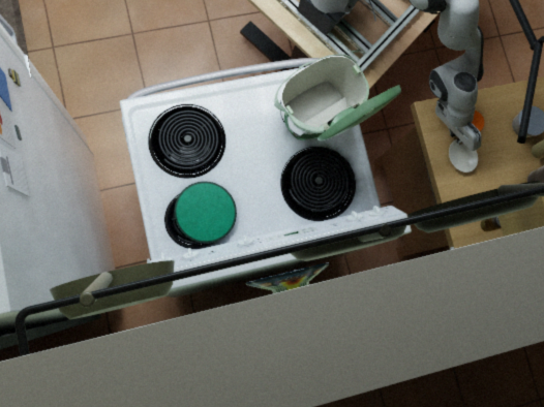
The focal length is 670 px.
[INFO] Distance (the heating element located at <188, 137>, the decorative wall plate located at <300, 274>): 0.8 meters
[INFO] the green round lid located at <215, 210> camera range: 2.1 meters
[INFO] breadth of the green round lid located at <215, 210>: 0.2 meters
